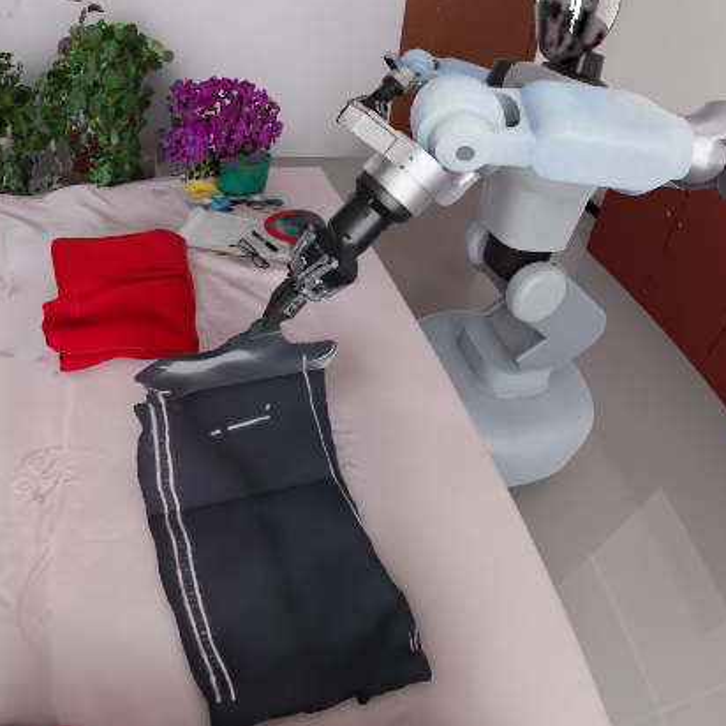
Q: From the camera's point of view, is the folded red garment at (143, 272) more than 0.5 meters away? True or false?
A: true
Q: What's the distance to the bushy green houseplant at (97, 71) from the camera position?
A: 1.191 meters
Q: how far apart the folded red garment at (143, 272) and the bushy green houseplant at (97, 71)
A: 0.820 meters
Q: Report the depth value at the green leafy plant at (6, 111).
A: 1.122 meters
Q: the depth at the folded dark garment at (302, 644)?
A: 0.543 meters
